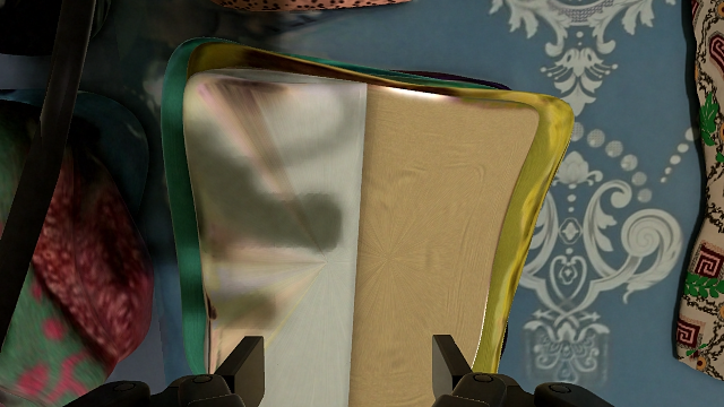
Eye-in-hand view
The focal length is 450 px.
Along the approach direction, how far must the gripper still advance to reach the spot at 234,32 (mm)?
~265 millimeters.
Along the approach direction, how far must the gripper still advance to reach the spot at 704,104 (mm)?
~223 millimeters.
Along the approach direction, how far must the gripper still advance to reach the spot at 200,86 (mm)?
~127 millimeters.
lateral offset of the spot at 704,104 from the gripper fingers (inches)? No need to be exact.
Right by 12 inches.
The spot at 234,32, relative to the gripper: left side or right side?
Left.
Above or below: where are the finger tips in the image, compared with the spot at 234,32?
Below.
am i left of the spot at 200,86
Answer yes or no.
No.
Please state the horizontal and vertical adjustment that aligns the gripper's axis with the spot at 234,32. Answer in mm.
Left by 116 millimeters and up by 218 millimeters.
